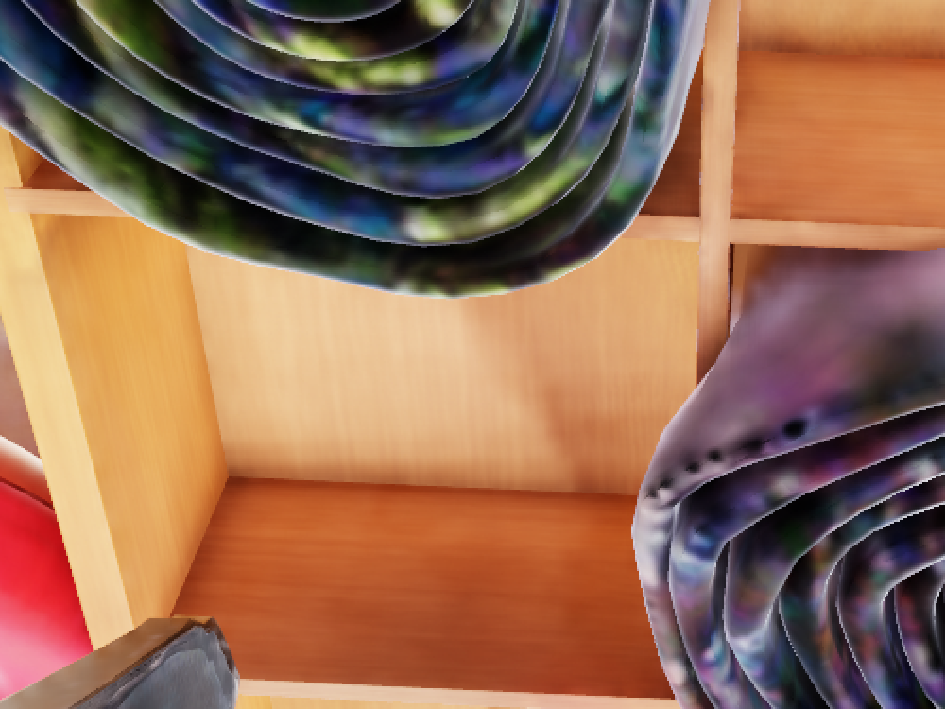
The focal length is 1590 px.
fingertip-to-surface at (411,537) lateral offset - Left by 52 mm
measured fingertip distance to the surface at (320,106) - 71 mm
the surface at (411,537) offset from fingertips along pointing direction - 79 mm
